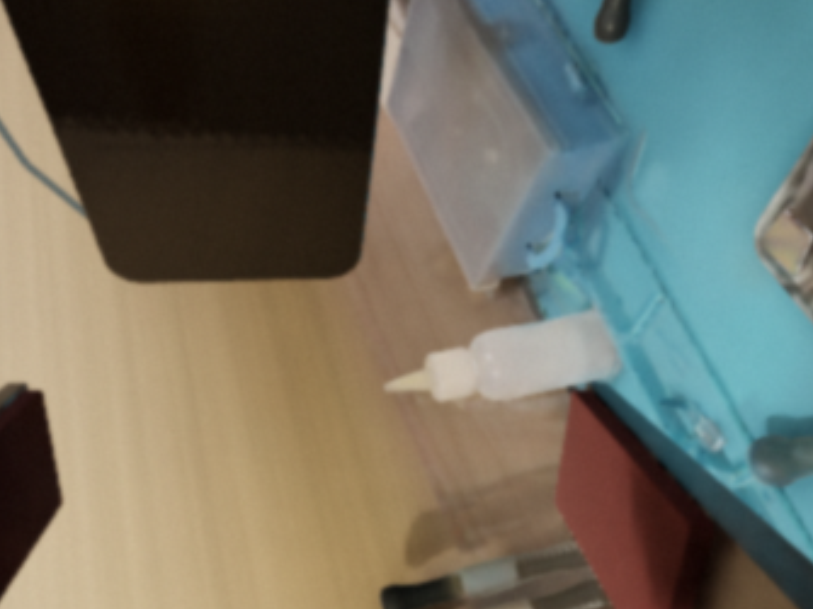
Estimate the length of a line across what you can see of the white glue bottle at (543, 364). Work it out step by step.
True span ~ 3.5 cm
Edges: (535, 323), (549, 390)
Apparent span = sqrt((549 - 535)**2 + (390 - 323)**2) = 68 px
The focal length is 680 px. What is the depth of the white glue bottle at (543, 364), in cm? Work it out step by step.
Distance from the camera = focal length * true span / apparent span = 680 * 3.5 / 68 = 35.0 cm
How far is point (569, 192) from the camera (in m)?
0.326
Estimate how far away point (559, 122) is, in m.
0.303
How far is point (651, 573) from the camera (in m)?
0.089
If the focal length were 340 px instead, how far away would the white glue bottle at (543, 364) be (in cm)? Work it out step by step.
Distance from the camera = focal length * true span / apparent span = 340 * 3.5 / 68 = 17.5 cm
